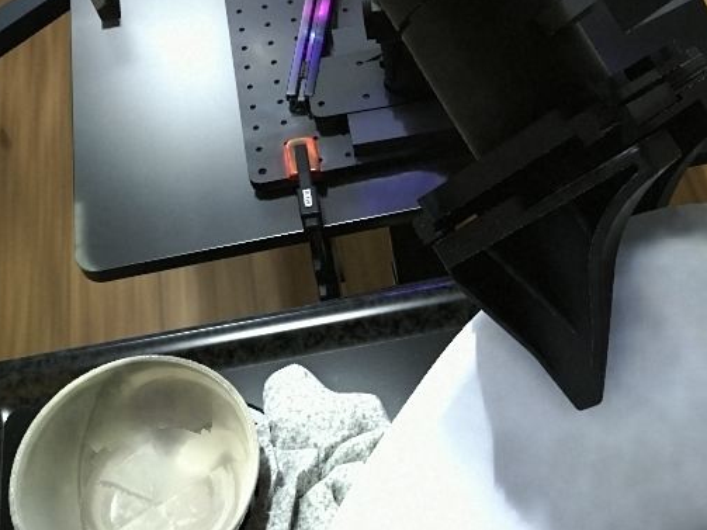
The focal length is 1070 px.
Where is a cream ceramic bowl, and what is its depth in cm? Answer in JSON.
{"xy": [131, 502], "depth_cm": 72.8}
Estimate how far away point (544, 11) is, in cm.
36.0
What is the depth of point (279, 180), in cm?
92.9
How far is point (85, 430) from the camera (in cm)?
72.1
